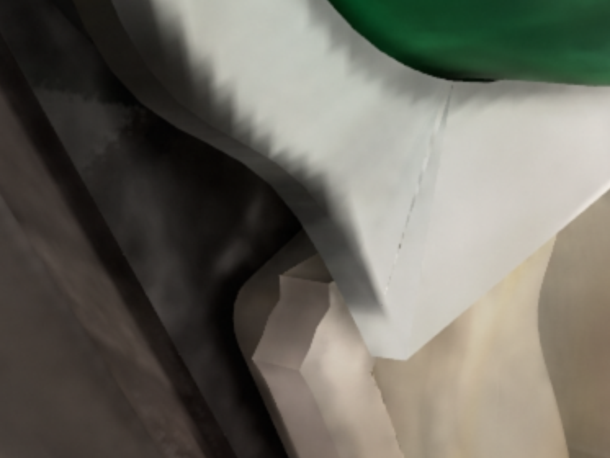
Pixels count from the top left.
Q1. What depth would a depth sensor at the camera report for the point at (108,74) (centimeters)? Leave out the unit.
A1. 13.5

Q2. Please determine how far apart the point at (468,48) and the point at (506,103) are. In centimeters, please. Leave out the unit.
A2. 1.6

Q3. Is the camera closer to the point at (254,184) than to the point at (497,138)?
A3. no

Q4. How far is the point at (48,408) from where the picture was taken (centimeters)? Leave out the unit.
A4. 18.0

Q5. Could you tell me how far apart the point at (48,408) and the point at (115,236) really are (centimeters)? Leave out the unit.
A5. 5.7

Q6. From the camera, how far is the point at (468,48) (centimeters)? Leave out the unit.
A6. 10.3

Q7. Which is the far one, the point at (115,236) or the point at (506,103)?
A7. point at (115,236)

